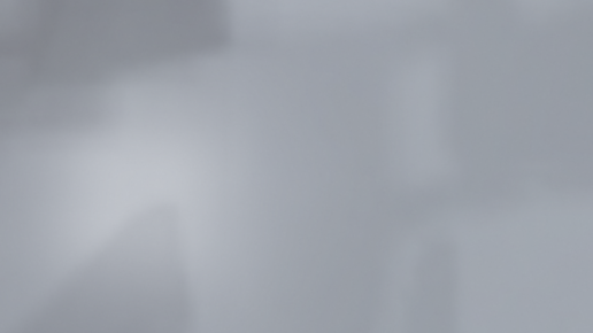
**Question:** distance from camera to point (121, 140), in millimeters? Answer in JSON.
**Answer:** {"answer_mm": 202}

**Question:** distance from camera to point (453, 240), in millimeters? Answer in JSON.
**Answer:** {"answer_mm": 224}

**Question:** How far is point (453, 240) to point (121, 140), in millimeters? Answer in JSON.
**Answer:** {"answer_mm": 60}

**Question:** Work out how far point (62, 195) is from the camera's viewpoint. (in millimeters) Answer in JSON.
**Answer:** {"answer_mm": 200}

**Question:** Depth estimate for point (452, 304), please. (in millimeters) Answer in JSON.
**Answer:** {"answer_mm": 225}

